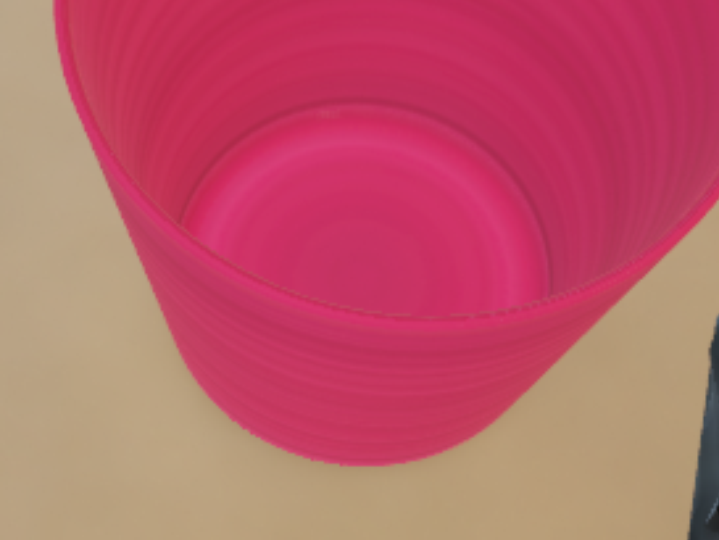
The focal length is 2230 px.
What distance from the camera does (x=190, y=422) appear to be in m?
0.300

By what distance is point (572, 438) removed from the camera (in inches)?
11.95

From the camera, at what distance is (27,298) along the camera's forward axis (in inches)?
12.02

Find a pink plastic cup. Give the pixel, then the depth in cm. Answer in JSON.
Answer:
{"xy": [359, 185], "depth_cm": 31.3}

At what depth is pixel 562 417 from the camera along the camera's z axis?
304mm

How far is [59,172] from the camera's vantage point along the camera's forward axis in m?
0.313
